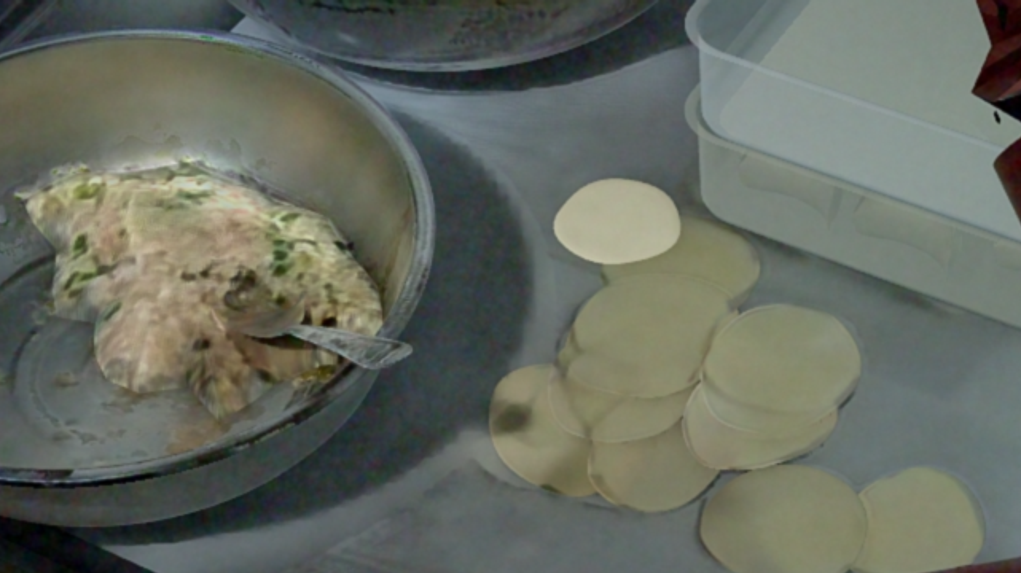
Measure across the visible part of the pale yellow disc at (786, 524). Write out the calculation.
Actual span ≈ 6.4 cm
Opposite edges: (712, 499), (861, 549)
Span in the image = √((861 − 712)² + (549 − 499)²) = 157 px
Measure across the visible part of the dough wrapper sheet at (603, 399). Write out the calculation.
Actual span ≈ 5.7 cm
Opposite edges: (548, 386), (680, 418)
Span in the image = √((680 − 548)² + (418 − 386)²) = 136 px
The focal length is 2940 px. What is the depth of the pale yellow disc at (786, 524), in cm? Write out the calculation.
Depth = focal length × actual span / span in the image = 2940 × 6.4 / 157 = 119.8 cm
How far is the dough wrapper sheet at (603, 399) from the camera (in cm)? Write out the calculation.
Depth = focal length × actual span / span in the image = 2940 × 5.7 / 136 = 123.2 cm
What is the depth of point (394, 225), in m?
1.21
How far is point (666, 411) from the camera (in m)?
1.20
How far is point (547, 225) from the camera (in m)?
1.29
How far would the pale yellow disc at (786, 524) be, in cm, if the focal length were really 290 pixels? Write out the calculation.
Depth = focal length × actual span / span in the image = 290 × 6.4 / 157 = 11.8 cm
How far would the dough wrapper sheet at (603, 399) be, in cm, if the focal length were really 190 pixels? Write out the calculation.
Depth = focal length × actual span / span in the image = 190 × 5.7 / 136 = 8.0 cm
